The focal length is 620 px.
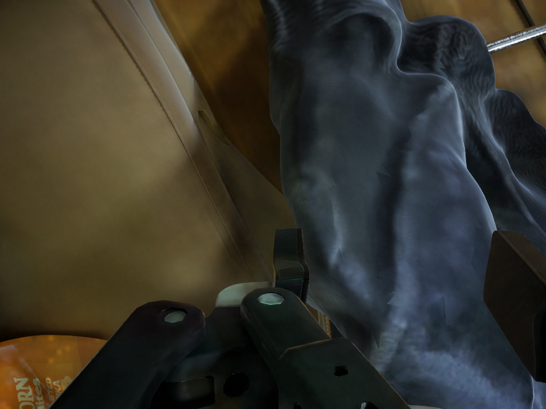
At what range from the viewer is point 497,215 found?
735mm

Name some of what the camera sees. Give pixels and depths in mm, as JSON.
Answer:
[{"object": "metal clothes rack", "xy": [493, 44], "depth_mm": 896}]

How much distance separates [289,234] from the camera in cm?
15.7

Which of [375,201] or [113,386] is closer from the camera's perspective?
[113,386]

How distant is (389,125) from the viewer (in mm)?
516

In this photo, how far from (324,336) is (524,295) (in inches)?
2.29

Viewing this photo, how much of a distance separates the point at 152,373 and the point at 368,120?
1.391ft

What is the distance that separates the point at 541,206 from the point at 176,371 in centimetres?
79.2

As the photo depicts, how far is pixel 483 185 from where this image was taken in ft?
2.55

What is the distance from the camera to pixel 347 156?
43.2cm

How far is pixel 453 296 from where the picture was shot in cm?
34.2

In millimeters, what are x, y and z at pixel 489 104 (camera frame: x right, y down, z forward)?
(323, -150, 921)

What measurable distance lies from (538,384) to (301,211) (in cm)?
21.9

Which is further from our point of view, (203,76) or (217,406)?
(203,76)

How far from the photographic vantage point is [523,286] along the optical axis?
5.59 inches

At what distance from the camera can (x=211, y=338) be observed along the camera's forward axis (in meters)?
0.12

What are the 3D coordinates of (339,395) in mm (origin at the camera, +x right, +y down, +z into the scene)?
(9, 27, 87)

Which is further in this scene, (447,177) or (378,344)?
(447,177)
